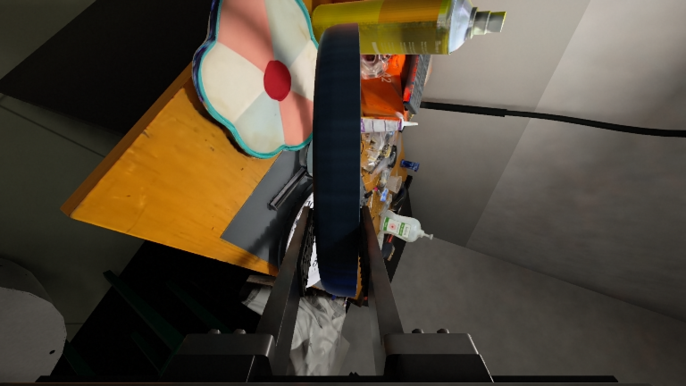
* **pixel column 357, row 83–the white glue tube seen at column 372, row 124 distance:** 42.1 cm
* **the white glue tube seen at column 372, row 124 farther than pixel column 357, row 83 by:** 40.6 cm
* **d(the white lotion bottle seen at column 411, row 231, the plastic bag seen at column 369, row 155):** 42.5 cm
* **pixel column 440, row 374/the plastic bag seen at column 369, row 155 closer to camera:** pixel column 440, row 374
